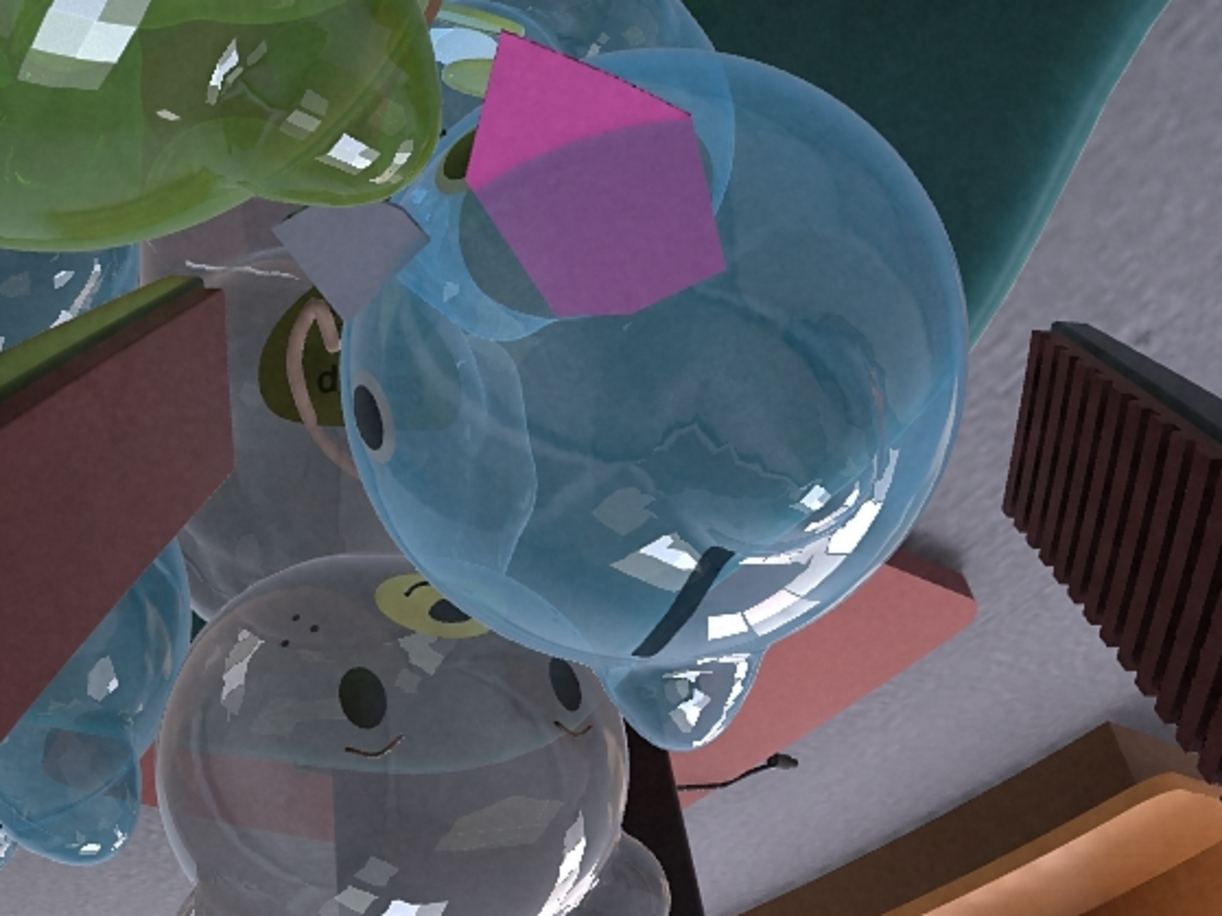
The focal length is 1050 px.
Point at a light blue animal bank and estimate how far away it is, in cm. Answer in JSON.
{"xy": [654, 388], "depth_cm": 10.2}
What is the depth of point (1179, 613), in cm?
7.5
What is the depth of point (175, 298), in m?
0.101
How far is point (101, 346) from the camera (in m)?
0.083
